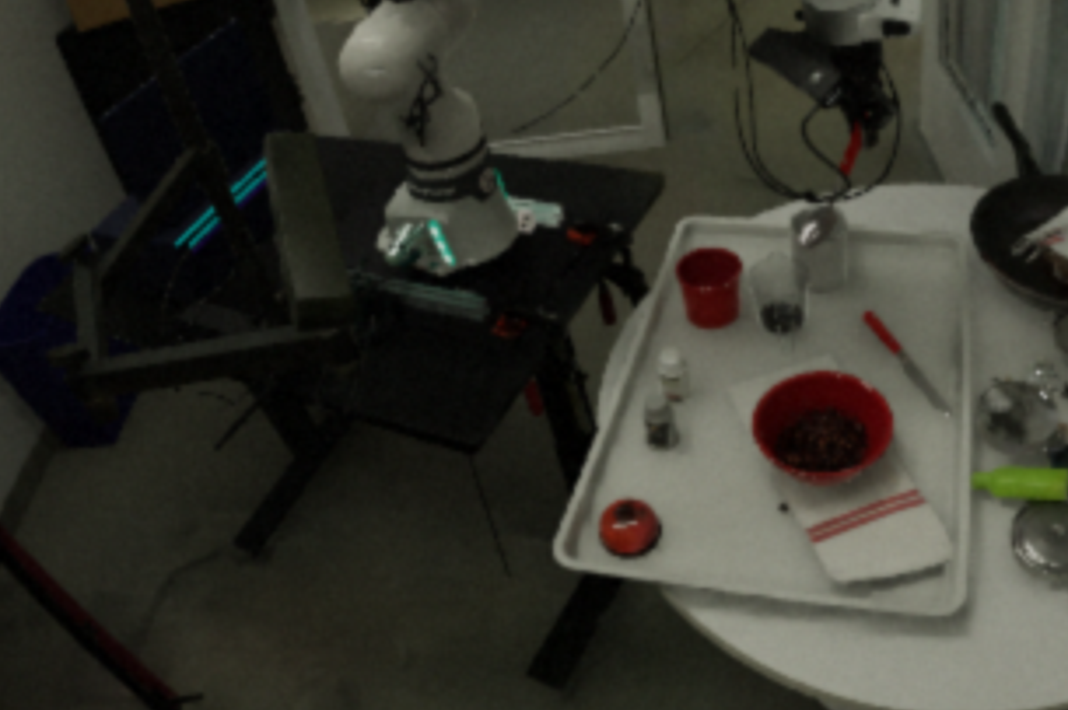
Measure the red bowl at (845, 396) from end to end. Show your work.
True span ~ 16.1 cm
Edges: (752, 428), (892, 428)
Span in pixels = 892 - 752 = 140 px
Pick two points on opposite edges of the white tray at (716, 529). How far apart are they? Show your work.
True span ~ 45.2 cm
Edges: (613, 388), (972, 428)
Span in pixels = sqrt((972 - 613)**2 + (428 - 388)**2) = 361 px
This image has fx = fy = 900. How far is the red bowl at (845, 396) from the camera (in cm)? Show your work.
Distance from the camera = focal length * true span / span in pixels = 900 * 16.1 / 140 = 103.5 cm
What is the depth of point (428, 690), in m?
1.624
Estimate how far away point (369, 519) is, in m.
1.973
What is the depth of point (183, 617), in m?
1.797
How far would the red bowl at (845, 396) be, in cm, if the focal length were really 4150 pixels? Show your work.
Distance from the camera = focal length * true span / span in pixels = 4150 * 16.1 / 140 = 477.2 cm
